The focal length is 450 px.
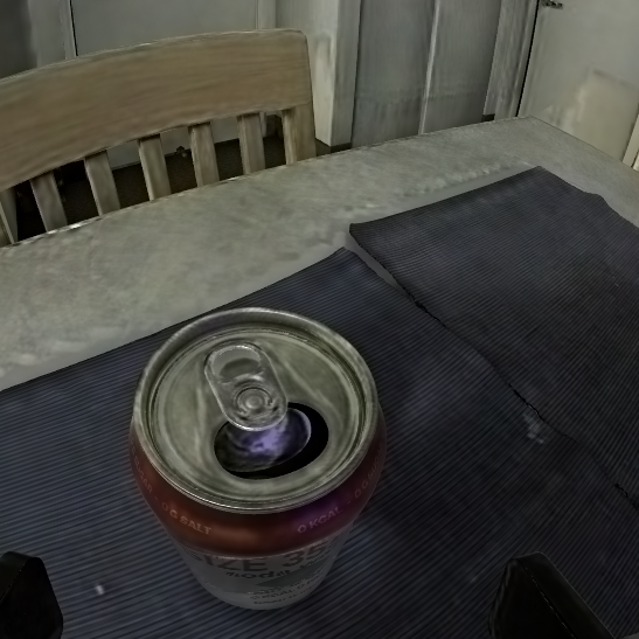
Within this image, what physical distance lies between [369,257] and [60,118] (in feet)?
1.025

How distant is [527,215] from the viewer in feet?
1.338

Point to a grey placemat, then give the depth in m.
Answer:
(620,360), 0.277 m

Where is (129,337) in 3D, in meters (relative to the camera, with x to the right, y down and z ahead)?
(-0.119, 0.013, 0.263)

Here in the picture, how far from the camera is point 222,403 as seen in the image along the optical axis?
9.7 centimetres

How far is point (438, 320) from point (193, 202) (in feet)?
0.776

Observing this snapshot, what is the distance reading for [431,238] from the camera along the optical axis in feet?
1.188

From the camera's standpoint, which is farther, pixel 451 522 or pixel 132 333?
pixel 132 333

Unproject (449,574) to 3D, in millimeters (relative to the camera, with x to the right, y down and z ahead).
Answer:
(60, 115, 174)

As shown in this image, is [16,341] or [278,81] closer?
[16,341]

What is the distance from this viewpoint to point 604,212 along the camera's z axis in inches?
17.08

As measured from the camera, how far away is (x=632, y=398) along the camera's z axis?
253mm

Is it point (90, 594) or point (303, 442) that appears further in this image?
point (90, 594)

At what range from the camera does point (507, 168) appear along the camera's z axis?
1.609 ft

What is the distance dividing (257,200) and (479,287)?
207 millimetres

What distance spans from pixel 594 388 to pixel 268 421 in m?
0.255

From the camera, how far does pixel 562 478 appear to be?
209 mm

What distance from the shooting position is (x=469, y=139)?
1.791ft
